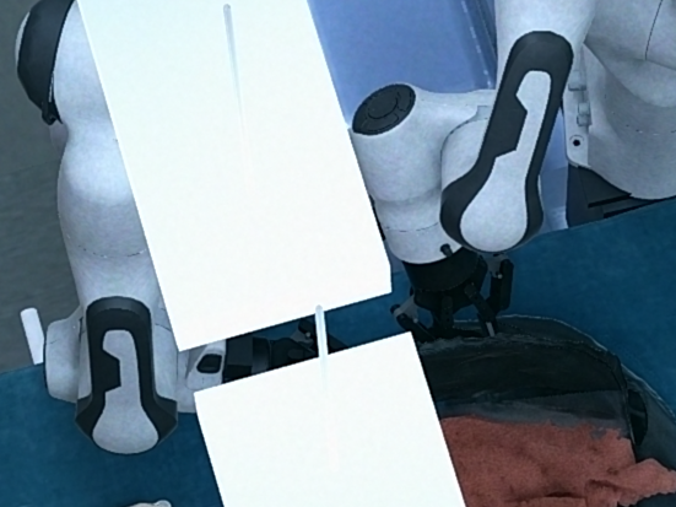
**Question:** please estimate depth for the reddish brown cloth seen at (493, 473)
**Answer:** Looking through the camera, the reddish brown cloth seen at (493, 473) is about 4.26 m away.

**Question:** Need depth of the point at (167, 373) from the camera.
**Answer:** The camera sees the point at (167, 373) at a depth of 4.09 m.

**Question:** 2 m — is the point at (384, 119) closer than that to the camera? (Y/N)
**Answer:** N

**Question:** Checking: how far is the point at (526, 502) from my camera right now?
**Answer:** The point at (526, 502) appears at a camera distance of 4.24 m.

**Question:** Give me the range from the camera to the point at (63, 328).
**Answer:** The point at (63, 328) appears at a camera distance of 4.16 m.

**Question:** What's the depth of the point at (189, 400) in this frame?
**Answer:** The point at (189, 400) appears at a camera distance of 4.19 m.

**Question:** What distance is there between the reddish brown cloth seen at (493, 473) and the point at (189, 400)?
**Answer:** From the reddish brown cloth seen at (493, 473) to the point at (189, 400) it is 0.32 m.

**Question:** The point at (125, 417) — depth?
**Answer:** As far as I can tell, the point at (125, 417) is 4.05 m from the camera.

